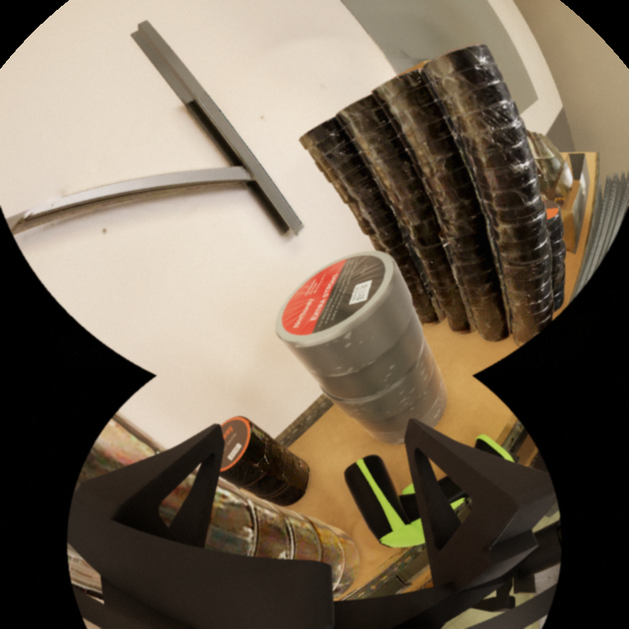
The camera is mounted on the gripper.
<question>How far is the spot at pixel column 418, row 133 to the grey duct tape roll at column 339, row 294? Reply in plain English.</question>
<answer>Between the spot at pixel column 418, row 133 and the grey duct tape roll at column 339, row 294, the distance is 0.193 metres.</answer>
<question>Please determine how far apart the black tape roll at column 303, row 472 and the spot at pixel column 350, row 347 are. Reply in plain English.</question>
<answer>The real-world distance between the black tape roll at column 303, row 472 and the spot at pixel column 350, row 347 is approximately 0.277 metres.</answer>
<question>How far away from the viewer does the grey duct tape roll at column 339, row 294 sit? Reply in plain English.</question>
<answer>The distance from the camera to the grey duct tape roll at column 339, row 294 is 0.278 metres.</answer>
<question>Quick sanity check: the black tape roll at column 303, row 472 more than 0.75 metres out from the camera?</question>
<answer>no</answer>
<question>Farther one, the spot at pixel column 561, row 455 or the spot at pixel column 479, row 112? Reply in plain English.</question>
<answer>Ranking the spot at pixel column 561, row 455 and the spot at pixel column 479, row 112 by depth, the farther comes out as the spot at pixel column 479, row 112.</answer>
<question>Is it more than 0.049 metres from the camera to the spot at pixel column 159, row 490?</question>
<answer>yes</answer>
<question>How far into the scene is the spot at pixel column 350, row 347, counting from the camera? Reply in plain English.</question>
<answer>The range from the camera to the spot at pixel column 350, row 347 is 0.240 metres.</answer>
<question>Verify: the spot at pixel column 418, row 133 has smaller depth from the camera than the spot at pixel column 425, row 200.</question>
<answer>yes</answer>
